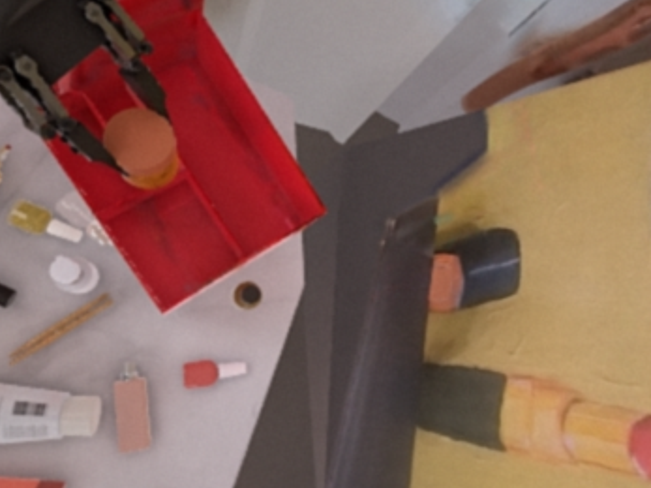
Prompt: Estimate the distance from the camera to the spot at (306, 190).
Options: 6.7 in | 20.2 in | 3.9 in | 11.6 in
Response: 20.2 in

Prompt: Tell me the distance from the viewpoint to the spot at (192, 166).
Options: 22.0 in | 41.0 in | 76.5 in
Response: 22.0 in

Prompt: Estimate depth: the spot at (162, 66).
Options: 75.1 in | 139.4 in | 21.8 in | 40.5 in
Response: 21.8 in

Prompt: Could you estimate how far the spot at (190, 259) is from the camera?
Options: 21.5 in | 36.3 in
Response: 21.5 in

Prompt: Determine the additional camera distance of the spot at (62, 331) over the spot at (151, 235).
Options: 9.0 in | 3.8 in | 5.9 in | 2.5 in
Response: 3.8 in

